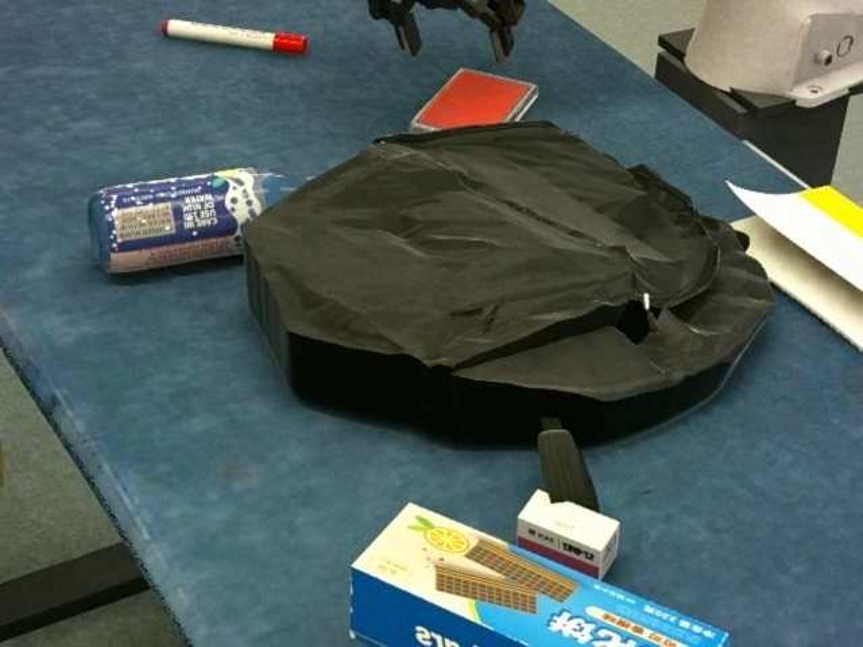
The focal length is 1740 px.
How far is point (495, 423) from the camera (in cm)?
122.7
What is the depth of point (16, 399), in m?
2.446
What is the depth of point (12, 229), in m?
1.445
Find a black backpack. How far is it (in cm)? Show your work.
Pixel: (664, 290)
Endpoints: (273, 204), (726, 380)
Size in the image = √((726 − 273)² + (380 − 204)²) = 486 px
Real size ≈ 37.4 cm
Depth = focal length × real size / size in the image = 1740 × 37.4 / 486 = 133.9 cm
